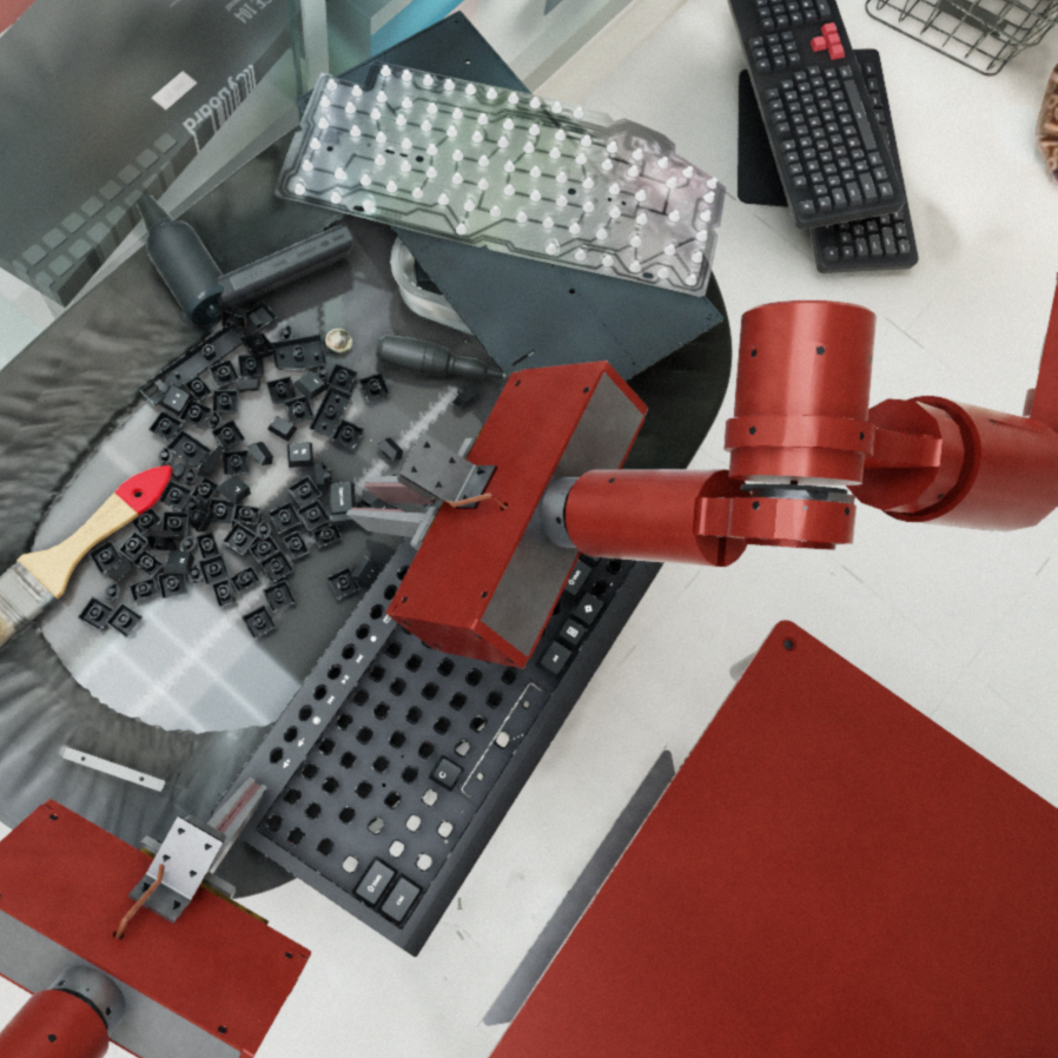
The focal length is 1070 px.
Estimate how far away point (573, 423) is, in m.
0.55
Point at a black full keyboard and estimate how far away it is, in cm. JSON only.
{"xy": [806, 117], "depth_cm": 129.7}
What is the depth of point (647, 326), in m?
0.74
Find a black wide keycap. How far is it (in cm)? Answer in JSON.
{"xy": [312, 356], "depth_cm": 77.8}
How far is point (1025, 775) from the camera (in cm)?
119.3
